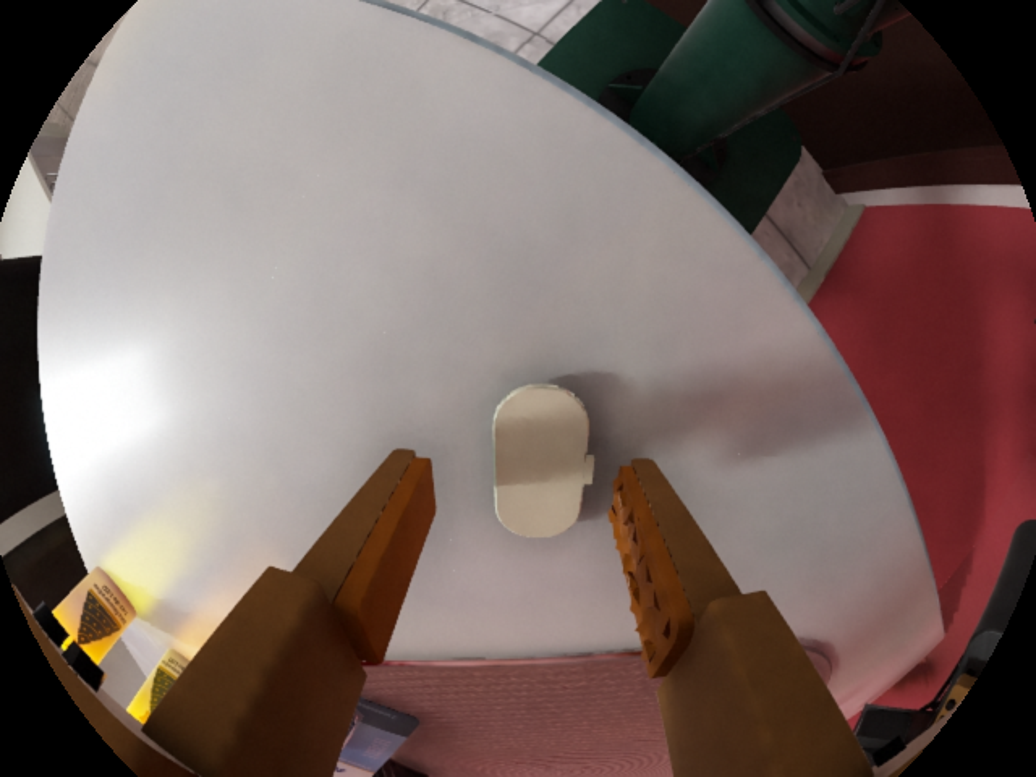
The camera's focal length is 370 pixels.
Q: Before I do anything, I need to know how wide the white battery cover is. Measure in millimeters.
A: 19
